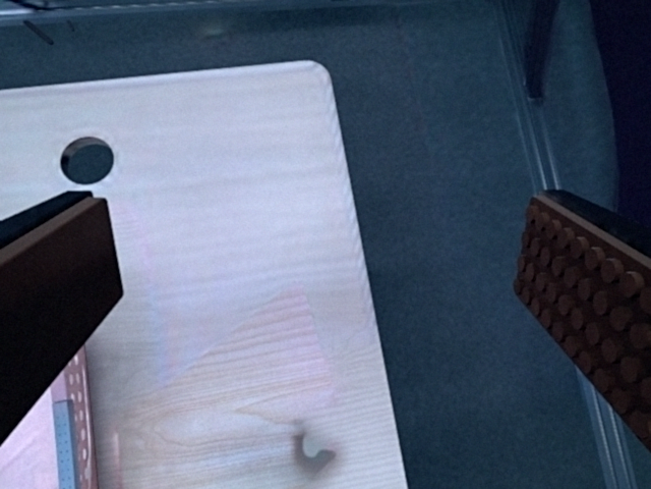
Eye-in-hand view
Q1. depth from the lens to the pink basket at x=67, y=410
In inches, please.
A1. 12.6 in

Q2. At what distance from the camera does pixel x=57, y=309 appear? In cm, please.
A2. 6.6 cm

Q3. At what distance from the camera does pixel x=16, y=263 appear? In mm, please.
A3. 57 mm

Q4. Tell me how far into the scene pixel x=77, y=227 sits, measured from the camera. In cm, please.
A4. 7.2 cm

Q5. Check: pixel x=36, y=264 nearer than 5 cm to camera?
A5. no

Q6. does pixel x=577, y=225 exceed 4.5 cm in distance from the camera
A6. yes

